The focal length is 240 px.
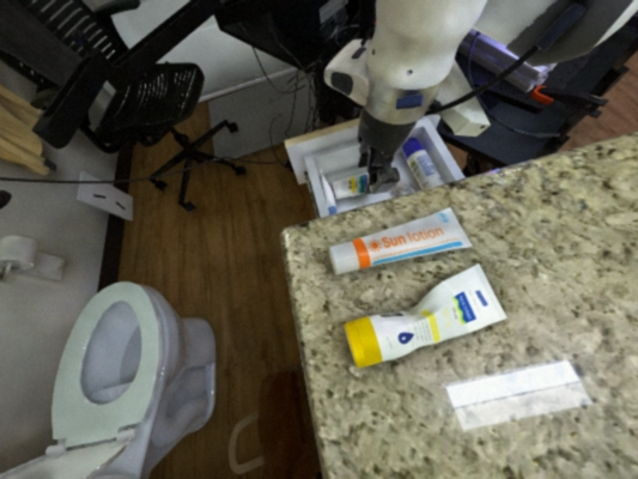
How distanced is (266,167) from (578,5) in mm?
1402

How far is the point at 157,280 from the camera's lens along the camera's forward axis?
4.091 feet

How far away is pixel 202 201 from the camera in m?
1.411

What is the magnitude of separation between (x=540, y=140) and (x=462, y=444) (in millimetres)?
522

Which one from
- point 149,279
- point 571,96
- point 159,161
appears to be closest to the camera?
point 571,96

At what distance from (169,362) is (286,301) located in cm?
51.8

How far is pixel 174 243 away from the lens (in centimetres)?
132.3

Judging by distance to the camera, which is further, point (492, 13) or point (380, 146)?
point (380, 146)

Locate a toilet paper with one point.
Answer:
[17, 250]

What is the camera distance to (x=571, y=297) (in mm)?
260

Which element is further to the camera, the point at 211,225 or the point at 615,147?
the point at 211,225

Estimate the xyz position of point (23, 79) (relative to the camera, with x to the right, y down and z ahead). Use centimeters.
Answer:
(-140.7, -75.8, 106.5)

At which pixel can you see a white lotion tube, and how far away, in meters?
[463,313], 0.252 meters

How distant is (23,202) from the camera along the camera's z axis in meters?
0.944

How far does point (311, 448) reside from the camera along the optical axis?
1.961 ft

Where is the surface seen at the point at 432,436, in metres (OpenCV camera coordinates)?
(0.104, 0.183, 0.229)

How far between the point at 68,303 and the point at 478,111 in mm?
1560

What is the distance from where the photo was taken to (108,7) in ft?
3.131

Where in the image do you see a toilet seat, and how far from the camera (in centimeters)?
[117,413], 63.5 centimeters

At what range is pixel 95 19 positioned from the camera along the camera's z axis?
0.966 m
